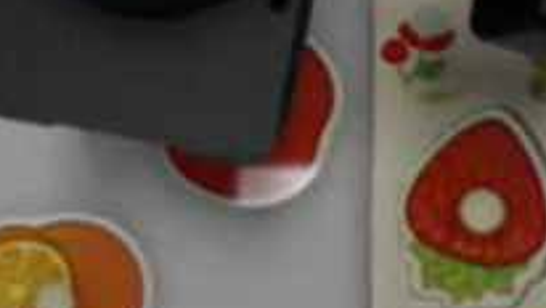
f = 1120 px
Query: Under 20 centimeters from the camera, the point at (263,216)?
1. Yes 2. No
Result: 2. No
Query: The point at (494,86) is how far from the camera?
1. 35.8 centimeters 2. 145.4 centimeters 3. 72.2 centimeters 4. 293.1 centimeters
Result: 1. 35.8 centimeters
Query: How far is the point at (41,272) from me, looking through this camera?
1. 35.3 centimeters 2. 65.2 centimeters
Result: 1. 35.3 centimeters
Query: what is distance between the point at (494,86) and the point at (41,272)
1. 15.4 centimeters 2. 10.2 centimeters 3. 34.7 centimeters 4. 23.1 centimeters
Result: 1. 15.4 centimeters
Query: Give me the depth of the point at (56,290).
1. 107.3 centimeters 2. 34.3 centimeters 3. 60.7 centimeters
Result: 2. 34.3 centimeters
Query: distance from camera to the point at (54,274)?
1. 74.3 centimeters 2. 35.3 centimeters
Result: 2. 35.3 centimeters
Query: At what distance from the camera does the point at (454,59) appear?
1. 53.2 centimeters 2. 35.9 centimeters
Result: 2. 35.9 centimeters
